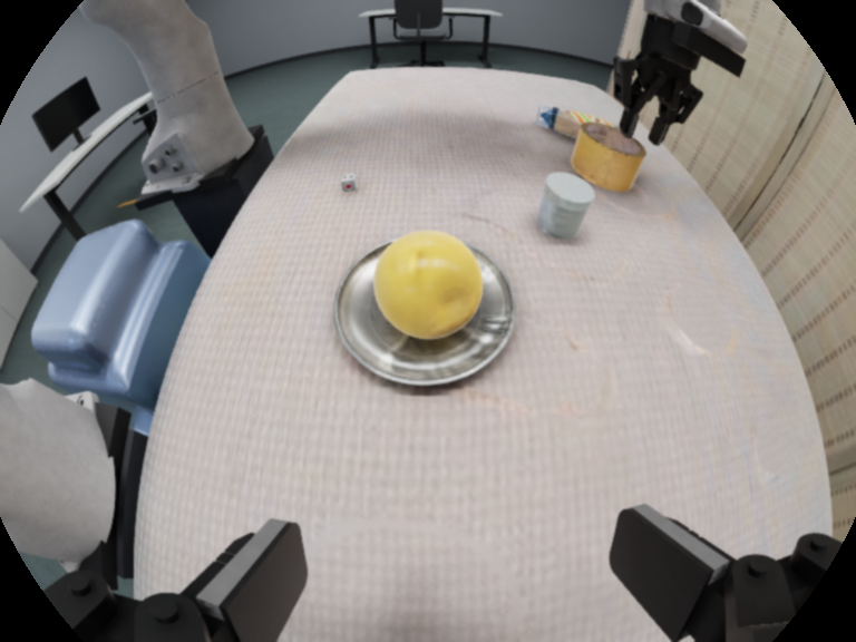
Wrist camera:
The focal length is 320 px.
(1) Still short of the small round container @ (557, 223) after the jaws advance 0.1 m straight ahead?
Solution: Yes
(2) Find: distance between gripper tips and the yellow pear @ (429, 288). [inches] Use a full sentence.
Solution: Measured from the fingertips, the yellow pear @ (429, 288) is 5.4 in away.
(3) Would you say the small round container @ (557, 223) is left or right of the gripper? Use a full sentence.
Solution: Relative to the gripper, the small round container @ (557, 223) is on the right.
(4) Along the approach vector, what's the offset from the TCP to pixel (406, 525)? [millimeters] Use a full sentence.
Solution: The remaining forward travel before the fingers are even with pixel (406, 525) is 102 mm.
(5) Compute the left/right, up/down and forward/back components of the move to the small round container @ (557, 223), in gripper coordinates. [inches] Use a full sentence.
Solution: The hand-frame displacement from the fingertips to the small round container @ (557, 223) is 4.4 in right, 6.6 in up and 7.7 in forward.
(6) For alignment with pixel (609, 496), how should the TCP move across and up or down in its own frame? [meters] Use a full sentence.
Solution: The alignment correction needed for pixel (609, 496) in the gripper's frame is 0.112 m right and 0.050 m down.
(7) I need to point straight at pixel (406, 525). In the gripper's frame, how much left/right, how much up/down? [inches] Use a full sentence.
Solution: To center pixel (406, 525) on the tool axis, the gripper moves 0.9 in left and 2.2 in down.
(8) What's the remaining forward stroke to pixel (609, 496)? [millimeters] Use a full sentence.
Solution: Moving straight along its axis, the tool tip reaches the level of pixel (609, 496) after 104 mm.
